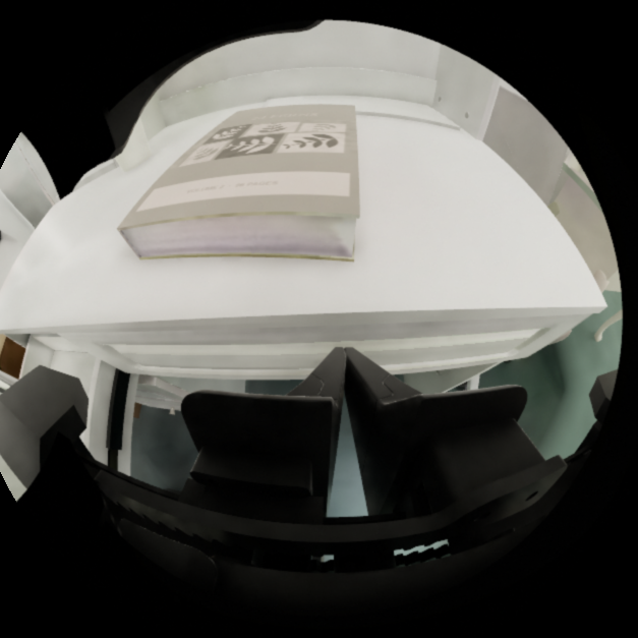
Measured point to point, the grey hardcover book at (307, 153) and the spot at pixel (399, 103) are 46cm apart.
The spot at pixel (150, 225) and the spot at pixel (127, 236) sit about 3cm from each other.
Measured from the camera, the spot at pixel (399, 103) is 37cm away.
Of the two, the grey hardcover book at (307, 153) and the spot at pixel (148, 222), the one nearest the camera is the spot at pixel (148, 222).
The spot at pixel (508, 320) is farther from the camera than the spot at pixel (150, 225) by 3cm.
